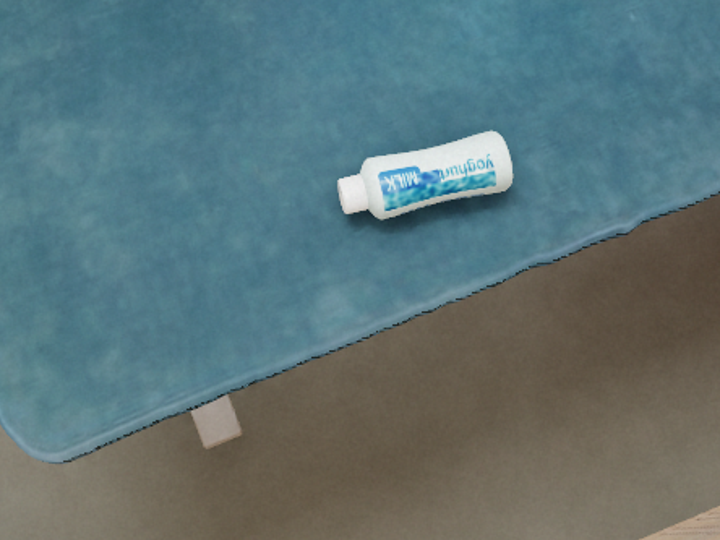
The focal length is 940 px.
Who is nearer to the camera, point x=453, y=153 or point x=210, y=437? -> Point x=453, y=153.
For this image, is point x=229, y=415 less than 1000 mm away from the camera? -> No.
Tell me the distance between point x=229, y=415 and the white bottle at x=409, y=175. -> Approx. 826 mm.
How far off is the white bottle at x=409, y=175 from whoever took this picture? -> Approx. 940 mm.
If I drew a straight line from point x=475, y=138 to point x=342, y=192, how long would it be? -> Approx. 149 mm.
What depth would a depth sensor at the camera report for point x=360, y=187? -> Approx. 947 mm.
